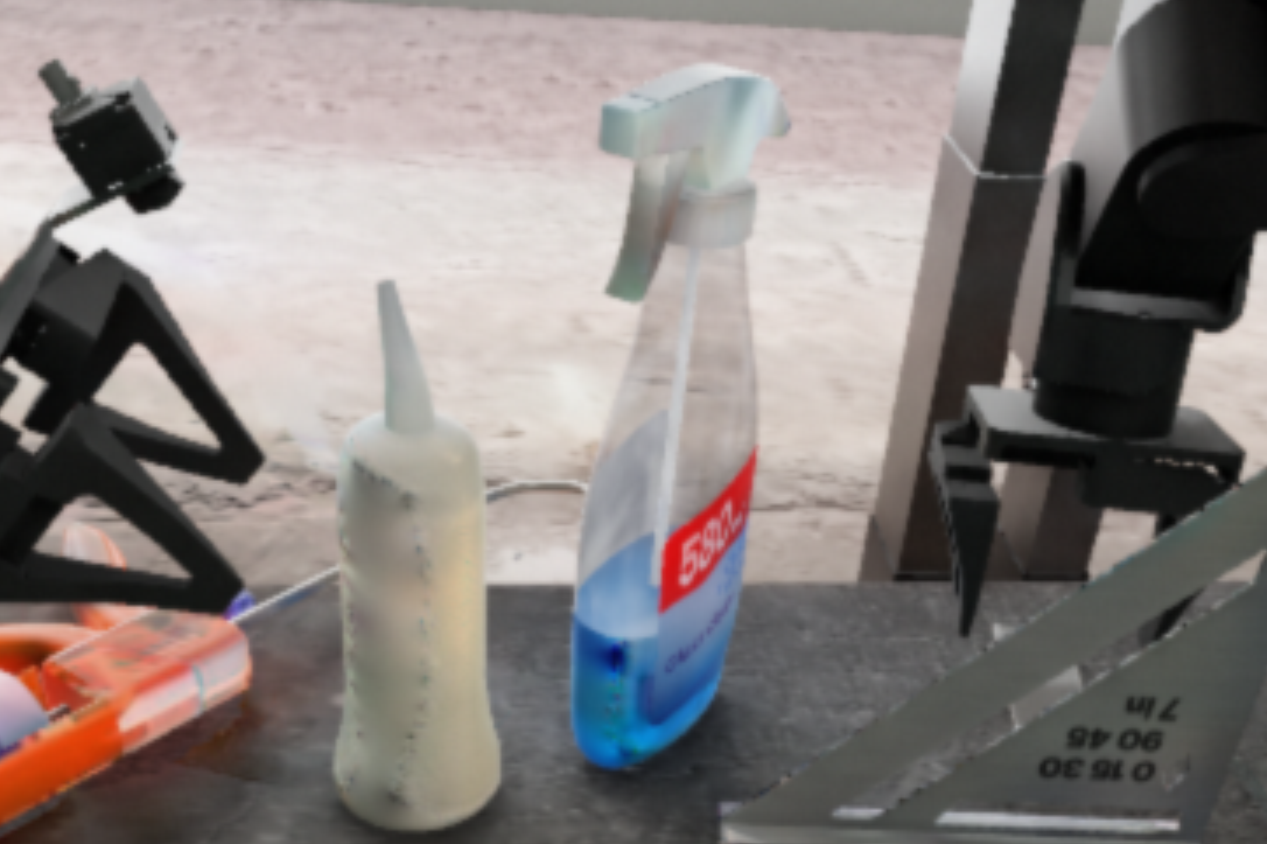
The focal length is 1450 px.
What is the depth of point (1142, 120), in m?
0.49
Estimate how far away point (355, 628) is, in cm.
49.9
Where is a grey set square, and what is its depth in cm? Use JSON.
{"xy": [1174, 709], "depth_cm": 52.4}
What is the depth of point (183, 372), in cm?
50.2
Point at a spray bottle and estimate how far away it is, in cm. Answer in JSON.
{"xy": [701, 390], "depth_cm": 50.1}
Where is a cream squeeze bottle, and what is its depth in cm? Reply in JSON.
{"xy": [425, 530], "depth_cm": 47.0}
